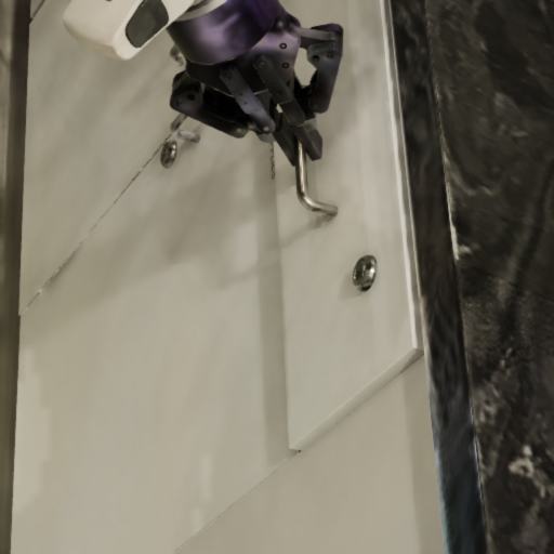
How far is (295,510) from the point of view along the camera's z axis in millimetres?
1174

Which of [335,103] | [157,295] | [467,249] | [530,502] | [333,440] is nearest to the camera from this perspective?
[530,502]

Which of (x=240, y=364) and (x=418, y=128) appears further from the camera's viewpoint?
(x=240, y=364)

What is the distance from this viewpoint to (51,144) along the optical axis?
1830 millimetres

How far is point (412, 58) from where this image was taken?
115.3 centimetres

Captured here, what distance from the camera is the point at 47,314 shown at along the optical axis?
1.722 meters

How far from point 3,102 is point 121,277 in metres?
0.567

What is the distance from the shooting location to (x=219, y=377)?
1.332 m

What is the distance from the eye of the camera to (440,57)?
1.136 m

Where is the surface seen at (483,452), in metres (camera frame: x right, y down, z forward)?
(0.118, 0.101, 0.986)

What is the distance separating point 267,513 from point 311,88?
11.75 inches

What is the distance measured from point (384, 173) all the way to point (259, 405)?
21.4 cm

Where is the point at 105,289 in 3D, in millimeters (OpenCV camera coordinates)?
(-159, 12, 1592)

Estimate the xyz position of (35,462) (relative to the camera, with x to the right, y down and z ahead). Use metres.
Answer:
(-0.233, 0.178, 1.656)

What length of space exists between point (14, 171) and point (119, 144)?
401 millimetres

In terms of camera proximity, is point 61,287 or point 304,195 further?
point 61,287

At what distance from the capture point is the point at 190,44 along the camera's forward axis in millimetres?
1113

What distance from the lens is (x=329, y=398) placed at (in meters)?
1.149

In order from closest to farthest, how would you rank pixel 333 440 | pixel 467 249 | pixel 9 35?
pixel 467 249
pixel 333 440
pixel 9 35

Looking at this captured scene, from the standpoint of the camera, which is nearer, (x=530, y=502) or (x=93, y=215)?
(x=530, y=502)

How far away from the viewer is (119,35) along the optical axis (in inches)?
41.49

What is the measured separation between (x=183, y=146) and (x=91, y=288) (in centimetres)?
19.9

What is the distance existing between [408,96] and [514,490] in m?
0.296
